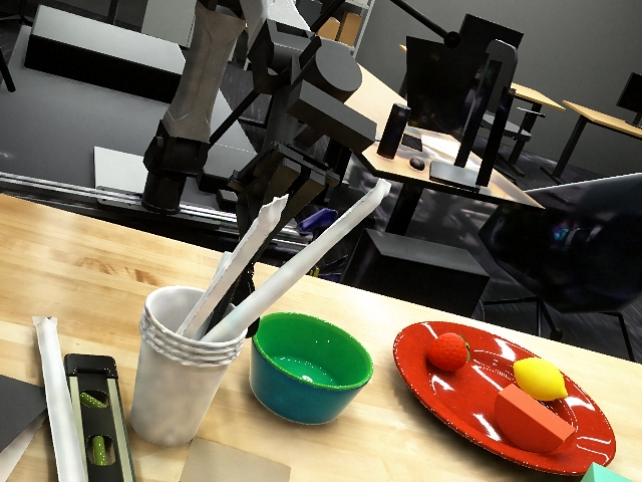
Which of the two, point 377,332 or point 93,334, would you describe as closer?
point 93,334

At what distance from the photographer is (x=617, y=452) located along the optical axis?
31.21 inches

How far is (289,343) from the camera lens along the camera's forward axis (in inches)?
27.96

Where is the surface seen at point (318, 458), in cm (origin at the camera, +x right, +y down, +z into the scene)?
(-0.2, 18.7, 61.1)

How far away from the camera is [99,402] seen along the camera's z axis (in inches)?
22.25

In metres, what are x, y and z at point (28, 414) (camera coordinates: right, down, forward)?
(-0.211, 0.125, 0.512)

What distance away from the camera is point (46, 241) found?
2.578 feet

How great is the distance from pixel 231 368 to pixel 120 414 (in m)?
0.150

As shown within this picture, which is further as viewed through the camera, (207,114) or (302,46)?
(207,114)

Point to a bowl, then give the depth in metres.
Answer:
(292, 357), 0.713 metres

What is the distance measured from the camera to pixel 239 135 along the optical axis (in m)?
1.801

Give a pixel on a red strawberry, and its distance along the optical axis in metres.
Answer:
[445, 344], 0.798 metres

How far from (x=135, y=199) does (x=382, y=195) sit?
2.455 ft

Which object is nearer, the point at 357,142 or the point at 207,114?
the point at 357,142

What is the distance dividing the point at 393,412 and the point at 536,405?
0.152m

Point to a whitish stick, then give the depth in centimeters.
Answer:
(204, 306), 48.1 centimeters

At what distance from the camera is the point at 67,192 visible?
3.580 ft

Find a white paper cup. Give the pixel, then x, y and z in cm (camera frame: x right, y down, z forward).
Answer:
(179,389), at (-10.6, 11.1, 52.9)

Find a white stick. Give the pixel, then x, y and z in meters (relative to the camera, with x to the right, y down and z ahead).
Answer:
(51, 362), at (-0.219, 0.098, 0.575)

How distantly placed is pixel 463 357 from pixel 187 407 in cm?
36.8

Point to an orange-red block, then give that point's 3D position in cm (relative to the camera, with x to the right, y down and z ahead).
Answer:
[534,427], at (21.4, 18.7, 71.0)

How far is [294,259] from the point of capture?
19.82 inches

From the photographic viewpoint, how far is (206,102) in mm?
1052
